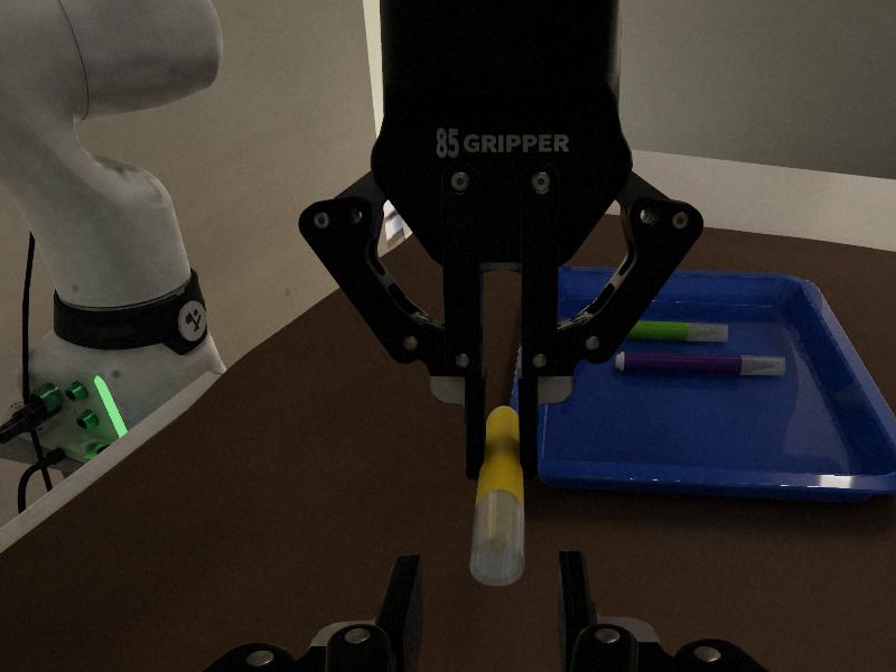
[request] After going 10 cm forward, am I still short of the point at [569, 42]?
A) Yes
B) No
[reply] B)
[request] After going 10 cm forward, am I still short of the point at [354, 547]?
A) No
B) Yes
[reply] B)
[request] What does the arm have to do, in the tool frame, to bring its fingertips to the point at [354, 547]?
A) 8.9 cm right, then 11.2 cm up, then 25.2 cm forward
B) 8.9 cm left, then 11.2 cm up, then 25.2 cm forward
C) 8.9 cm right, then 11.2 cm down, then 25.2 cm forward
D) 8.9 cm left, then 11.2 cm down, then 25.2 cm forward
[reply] D)
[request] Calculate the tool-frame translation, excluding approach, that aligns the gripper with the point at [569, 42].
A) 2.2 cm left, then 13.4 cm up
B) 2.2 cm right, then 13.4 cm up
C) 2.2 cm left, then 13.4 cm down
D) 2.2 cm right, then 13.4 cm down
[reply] B)
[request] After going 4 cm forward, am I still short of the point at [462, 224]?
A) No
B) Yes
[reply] B)
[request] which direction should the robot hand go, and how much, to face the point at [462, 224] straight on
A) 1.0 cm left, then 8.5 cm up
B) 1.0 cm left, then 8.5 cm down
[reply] A)
